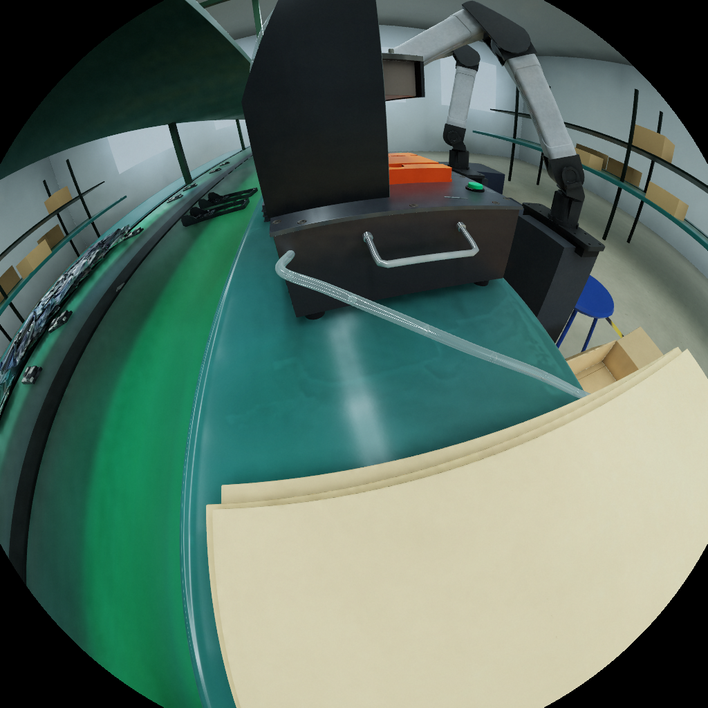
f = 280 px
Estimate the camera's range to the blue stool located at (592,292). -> Maybe 73.6 cm.
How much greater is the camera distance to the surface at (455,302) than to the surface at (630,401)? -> by 14.0 cm
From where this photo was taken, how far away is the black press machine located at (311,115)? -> The black press machine located at (311,115) sits about 15.3 cm away.
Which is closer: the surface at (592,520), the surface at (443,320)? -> It's the surface at (592,520).
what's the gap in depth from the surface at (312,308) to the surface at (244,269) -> Around 10.9 cm, I think.
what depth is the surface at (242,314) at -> I'd say 29.3 cm.
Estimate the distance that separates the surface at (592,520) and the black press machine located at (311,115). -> Around 32.7 cm, point to point.
